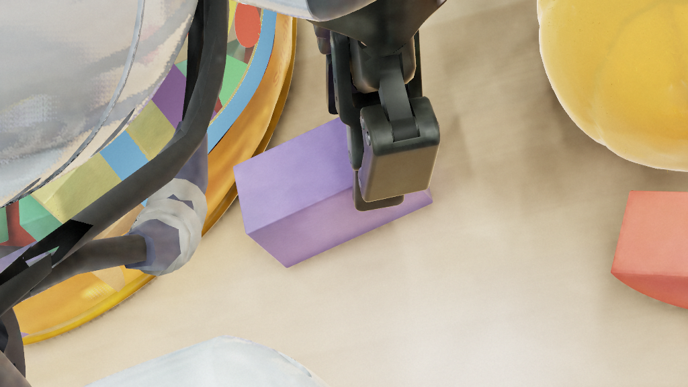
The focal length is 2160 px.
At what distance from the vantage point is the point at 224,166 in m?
0.988

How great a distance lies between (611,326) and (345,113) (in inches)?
5.51

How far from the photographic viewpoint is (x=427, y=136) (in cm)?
82.9

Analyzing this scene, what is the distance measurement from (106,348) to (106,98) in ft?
1.939

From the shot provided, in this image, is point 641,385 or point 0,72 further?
point 641,385

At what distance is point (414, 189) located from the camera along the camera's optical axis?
87.5 cm

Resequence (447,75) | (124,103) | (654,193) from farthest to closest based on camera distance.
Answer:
1. (447,75)
2. (654,193)
3. (124,103)

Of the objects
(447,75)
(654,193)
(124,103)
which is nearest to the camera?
(124,103)

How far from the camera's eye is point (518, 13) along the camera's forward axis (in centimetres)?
97.8

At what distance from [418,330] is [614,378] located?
0.096 meters

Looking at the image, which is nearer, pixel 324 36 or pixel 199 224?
pixel 199 224

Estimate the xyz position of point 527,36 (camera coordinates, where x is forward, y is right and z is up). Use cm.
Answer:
(97.0, 8.2, 7.0)

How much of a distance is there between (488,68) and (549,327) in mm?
136

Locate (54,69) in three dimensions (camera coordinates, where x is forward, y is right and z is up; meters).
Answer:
(0.391, -0.052, 0.022)

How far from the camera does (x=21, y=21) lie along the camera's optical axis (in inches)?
14.76

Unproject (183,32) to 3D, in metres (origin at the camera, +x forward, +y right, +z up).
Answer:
(0.461, -0.034, 0.034)

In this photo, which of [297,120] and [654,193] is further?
[297,120]

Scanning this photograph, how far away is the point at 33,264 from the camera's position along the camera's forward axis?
33.9 cm

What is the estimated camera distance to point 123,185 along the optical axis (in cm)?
38.1

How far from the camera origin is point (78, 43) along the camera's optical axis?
0.397 m

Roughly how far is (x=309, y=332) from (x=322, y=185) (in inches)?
2.64

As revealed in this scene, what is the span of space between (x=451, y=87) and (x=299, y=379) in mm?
373

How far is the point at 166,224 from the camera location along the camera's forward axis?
0.430 metres
